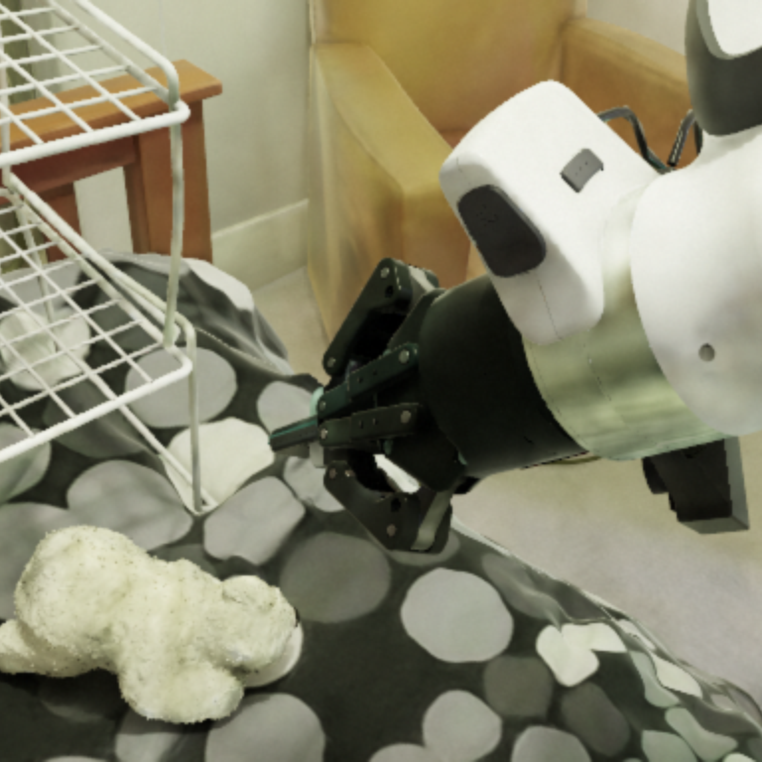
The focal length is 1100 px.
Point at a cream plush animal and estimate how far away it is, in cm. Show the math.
Position in the image: (137, 610)
Edges: (16, 587), (268, 668)
Span in the image = √((268 − 16)² + (668 − 587)²) = 265 px
Real span ≈ 15.9 cm
Depth = focal length × real span / span in the image = 1100 × 15.9 / 265 = 66.0 cm
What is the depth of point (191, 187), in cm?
112.3
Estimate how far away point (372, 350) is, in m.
0.493
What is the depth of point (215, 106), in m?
2.116
